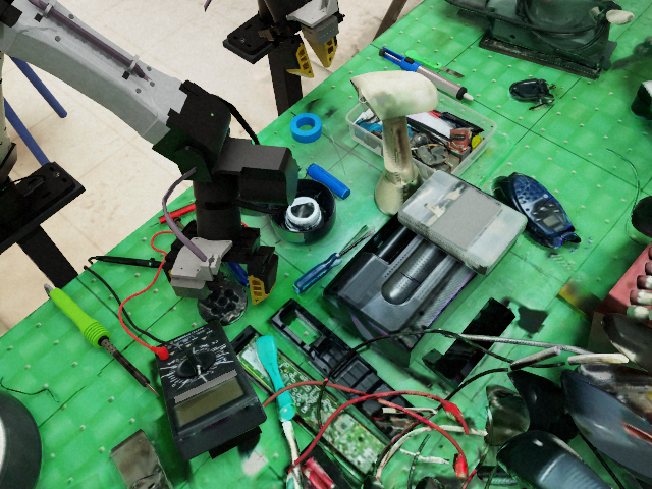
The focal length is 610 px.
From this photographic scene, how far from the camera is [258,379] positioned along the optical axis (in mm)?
772

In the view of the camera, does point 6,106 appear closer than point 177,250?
No

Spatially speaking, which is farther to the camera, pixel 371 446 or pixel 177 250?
pixel 177 250

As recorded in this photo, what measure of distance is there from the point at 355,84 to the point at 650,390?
0.460 m

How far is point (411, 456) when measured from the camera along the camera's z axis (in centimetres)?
69.6

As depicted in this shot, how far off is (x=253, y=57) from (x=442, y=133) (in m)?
0.381

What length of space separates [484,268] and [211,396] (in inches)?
13.76

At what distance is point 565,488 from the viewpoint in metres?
0.623

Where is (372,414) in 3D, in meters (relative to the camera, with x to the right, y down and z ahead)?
(0.056, 0.205, 0.736)

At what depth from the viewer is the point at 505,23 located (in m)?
1.034

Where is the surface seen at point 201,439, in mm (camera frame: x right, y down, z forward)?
(-124, 194, 606)

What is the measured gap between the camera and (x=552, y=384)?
2.187ft

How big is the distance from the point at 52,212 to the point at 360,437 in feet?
1.892

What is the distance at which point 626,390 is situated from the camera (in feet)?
2.159

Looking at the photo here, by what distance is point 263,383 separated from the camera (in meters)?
0.769

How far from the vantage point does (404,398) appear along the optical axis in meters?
0.745

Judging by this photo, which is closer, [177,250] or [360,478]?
[360,478]

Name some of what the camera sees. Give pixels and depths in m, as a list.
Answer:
- black open casing [331, 348]: 0.786 m
- blue handheld radio [556, 227]: 0.841 m
- grey plastic case [453, 224]: 0.766 m
- black multimeter [212, 368]: 0.694 m
- blue desoldering pump [384, 51]: 1.079 m
- blue cylinder battery [333, 181]: 0.922 m
